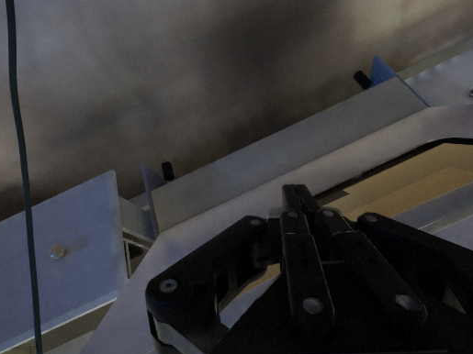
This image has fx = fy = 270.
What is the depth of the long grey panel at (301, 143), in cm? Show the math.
True span: about 71.8 cm
Edge pixels: (155, 212), (412, 91)
Span in the image = sqrt((412 - 155)^2 + (212 - 91)^2) = 284 px
Depth = focal length * true span / span in the image = 270 * 71.8 / 284 = 68.3 cm
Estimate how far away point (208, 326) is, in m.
0.082
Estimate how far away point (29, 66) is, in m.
0.506
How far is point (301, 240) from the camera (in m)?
0.101
